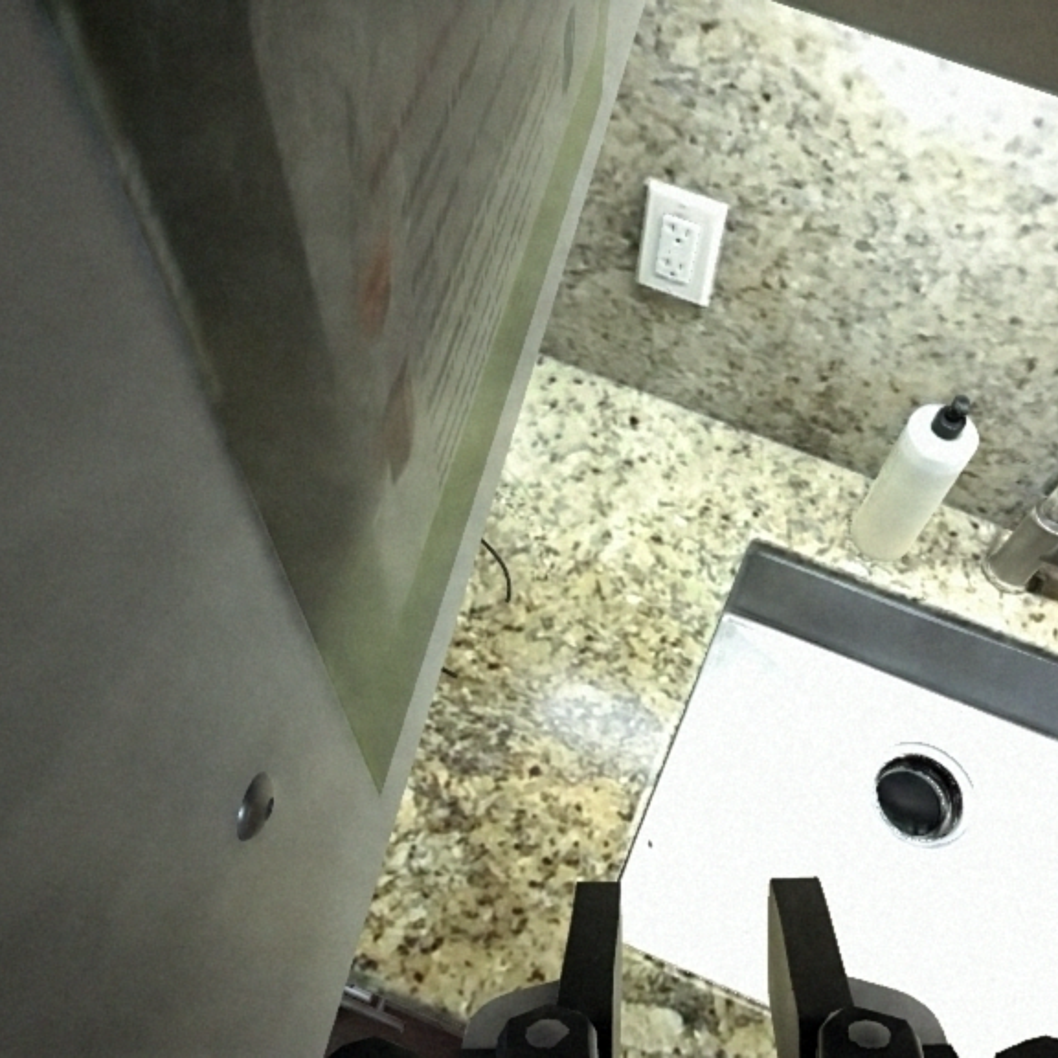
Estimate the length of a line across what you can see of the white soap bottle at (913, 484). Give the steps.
True size: about 6.0 cm
Edge pixels: (882, 466), (941, 501)
Size in the image = sqrt((941 - 882)^2 + (501 - 466)^2) = 69 px
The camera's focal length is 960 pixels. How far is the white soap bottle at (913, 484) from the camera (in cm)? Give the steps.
Depth = focal length * true size / size in the image = 960 * 6.0 / 69 = 83.5 cm
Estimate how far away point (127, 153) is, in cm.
6.2
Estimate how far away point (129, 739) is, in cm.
7.9
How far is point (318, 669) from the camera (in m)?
0.125
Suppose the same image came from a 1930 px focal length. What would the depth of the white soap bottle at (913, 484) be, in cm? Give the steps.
Depth = focal length * true size / size in the image = 1930 * 6.0 / 69 = 167.8 cm
